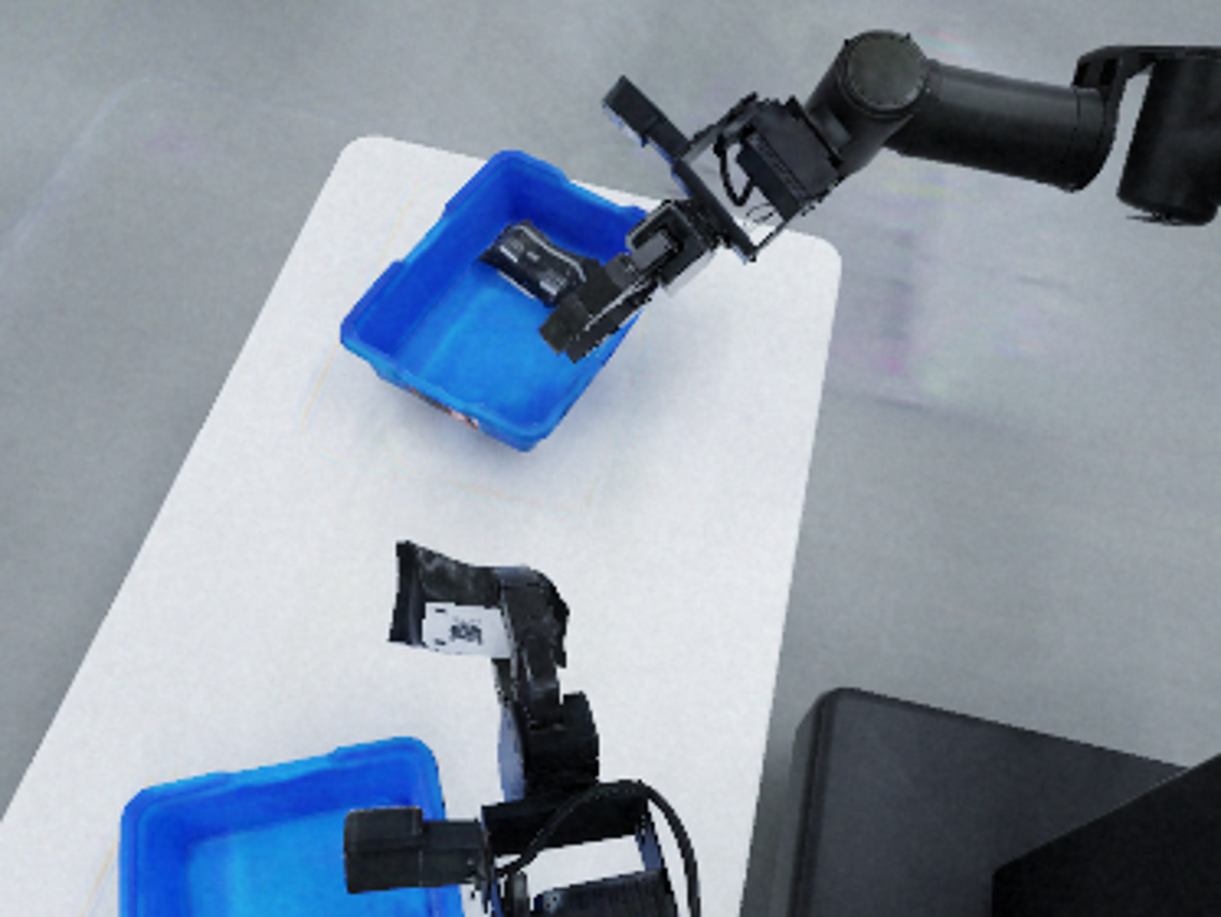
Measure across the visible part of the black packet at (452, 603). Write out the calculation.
Physical span: about 7.0 cm
Edge pixels: (447, 654), (457, 560)
Span in the image = sqrt((457 - 447)^2 + (654 - 560)^2) = 95 px
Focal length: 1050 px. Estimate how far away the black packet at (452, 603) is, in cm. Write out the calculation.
Distance = focal length * physical span / span in the image = 1050 * 7.0 / 95 = 77.4 cm
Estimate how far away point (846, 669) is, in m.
1.79
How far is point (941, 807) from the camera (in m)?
1.41
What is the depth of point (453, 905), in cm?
77.9
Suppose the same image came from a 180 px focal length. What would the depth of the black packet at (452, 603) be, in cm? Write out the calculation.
Distance = focal length * physical span / span in the image = 180 * 7.0 / 95 = 13.3 cm
